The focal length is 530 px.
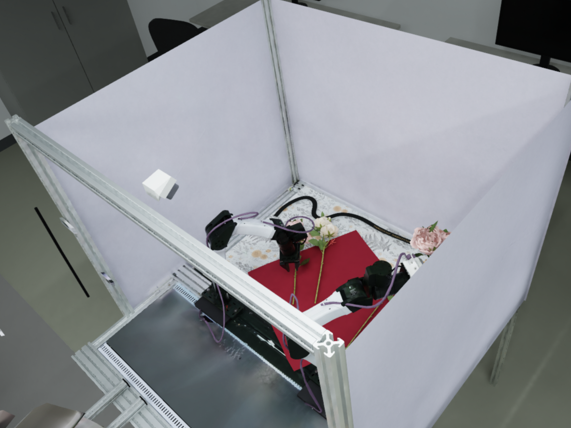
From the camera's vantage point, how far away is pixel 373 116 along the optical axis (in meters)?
2.107

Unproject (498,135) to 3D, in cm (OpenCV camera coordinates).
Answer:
(70.2, -26.0, 174.6)

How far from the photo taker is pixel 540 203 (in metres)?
1.625

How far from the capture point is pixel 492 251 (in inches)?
56.83

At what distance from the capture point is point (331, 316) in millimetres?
1549

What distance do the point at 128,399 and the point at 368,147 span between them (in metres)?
1.379

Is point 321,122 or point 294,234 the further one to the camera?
point 321,122

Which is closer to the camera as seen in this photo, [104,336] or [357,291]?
[357,291]

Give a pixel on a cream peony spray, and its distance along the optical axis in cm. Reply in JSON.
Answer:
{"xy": [327, 226], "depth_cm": 239.8}

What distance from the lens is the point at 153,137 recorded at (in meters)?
2.013

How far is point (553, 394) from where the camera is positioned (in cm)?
253.9

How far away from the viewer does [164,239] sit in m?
1.159

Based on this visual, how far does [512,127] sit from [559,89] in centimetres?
20.8

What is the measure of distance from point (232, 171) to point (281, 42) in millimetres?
603

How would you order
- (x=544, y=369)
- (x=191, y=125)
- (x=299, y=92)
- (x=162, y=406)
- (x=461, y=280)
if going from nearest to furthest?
(x=461, y=280), (x=162, y=406), (x=191, y=125), (x=299, y=92), (x=544, y=369)

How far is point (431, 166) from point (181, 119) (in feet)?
3.229

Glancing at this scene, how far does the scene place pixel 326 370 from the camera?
96.9 cm

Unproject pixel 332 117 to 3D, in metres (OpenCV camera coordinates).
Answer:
(0.203, -0.414, 2.287)
